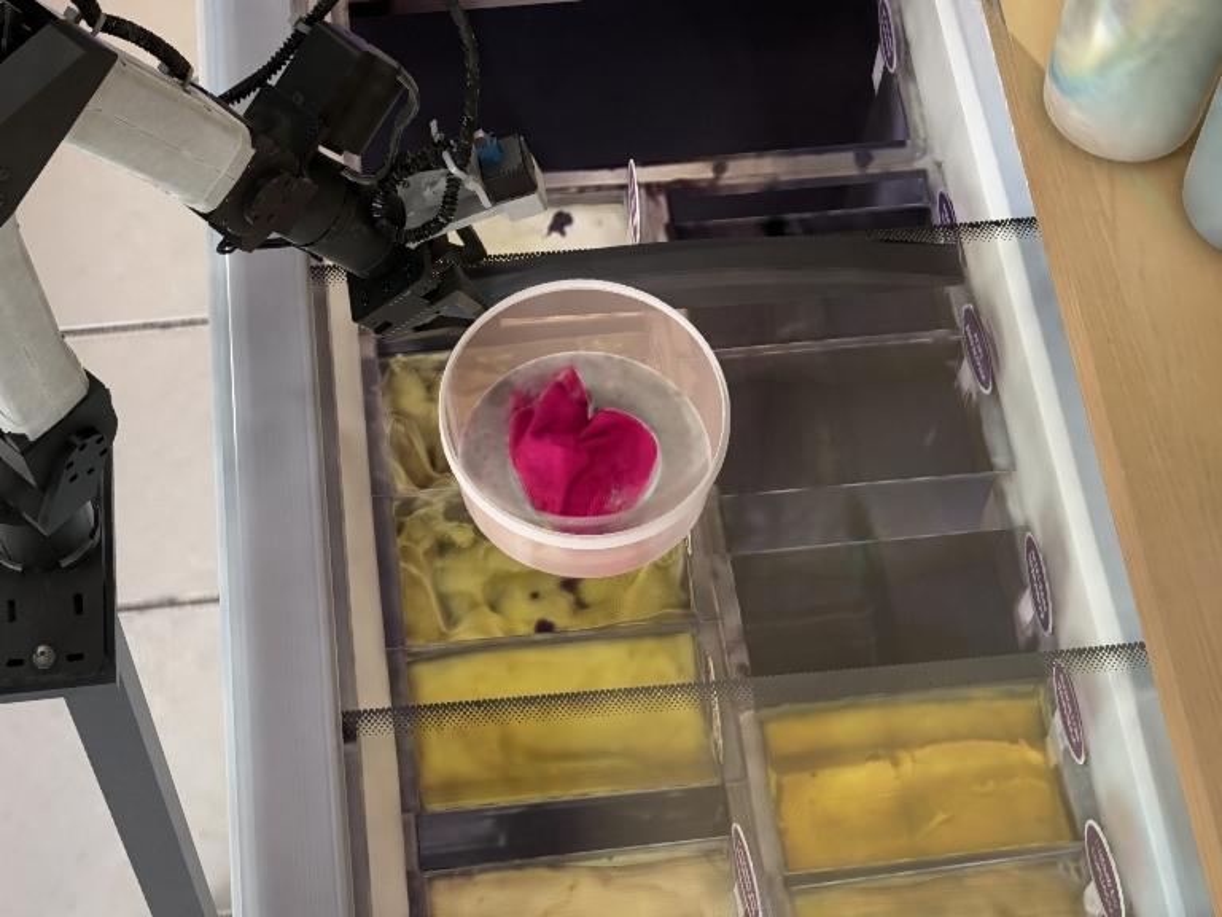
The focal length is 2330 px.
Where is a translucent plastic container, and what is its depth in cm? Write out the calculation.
Position in the image: (597, 325)
Opposite edges: (584, 280), (584, 577)
Apparent size = 577 - 280 = 297 px
Real size ~ 19.0 cm
Depth = focal length * real size / apparent size = 2330 * 19.0 / 297 = 149.1 cm
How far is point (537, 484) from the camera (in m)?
1.450
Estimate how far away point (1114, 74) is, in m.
1.206
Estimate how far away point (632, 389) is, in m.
1.507
